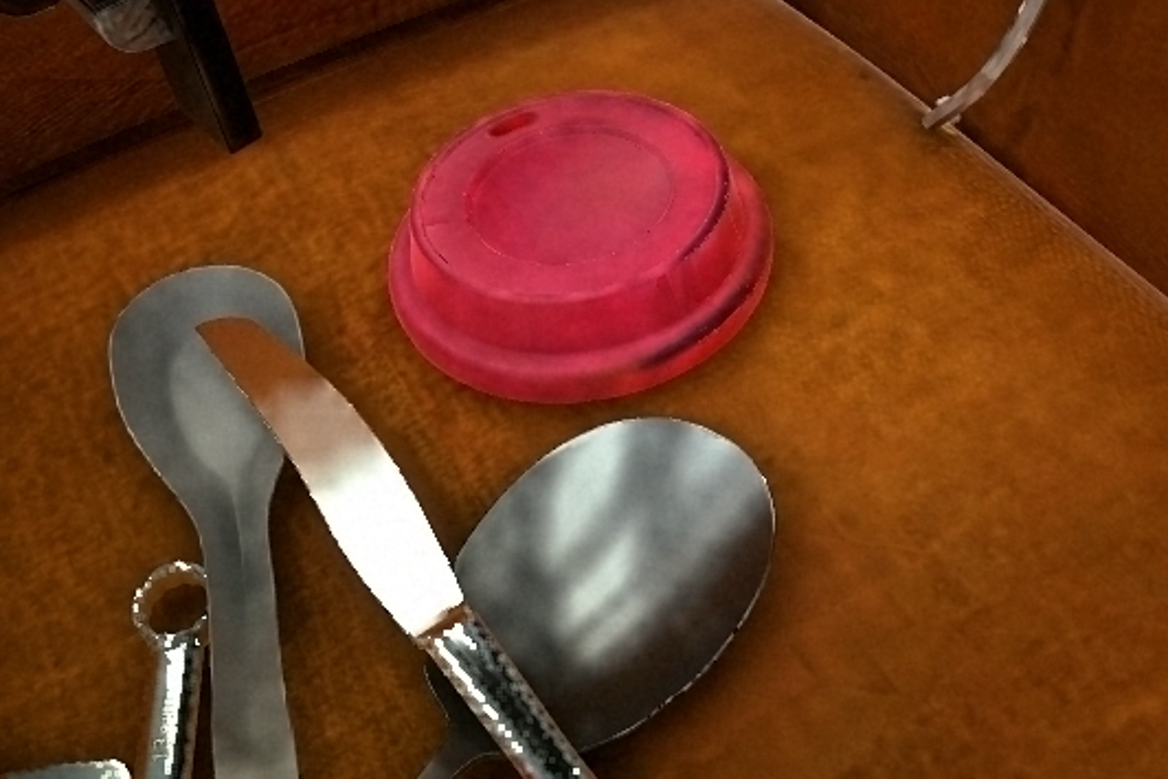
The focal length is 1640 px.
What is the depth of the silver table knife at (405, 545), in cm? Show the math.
True span ≈ 1.8 cm
Endpoints: (358, 577), (432, 528)
Span in the image = √((432 − 358)² + (577 − 528)²) = 89 px
Depth = focal length × true span ÷ span in the image = 1640 × 1.8 ÷ 89 = 33.2 cm
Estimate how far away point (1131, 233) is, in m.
0.45
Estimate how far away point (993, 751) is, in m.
0.31
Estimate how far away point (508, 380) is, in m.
0.38
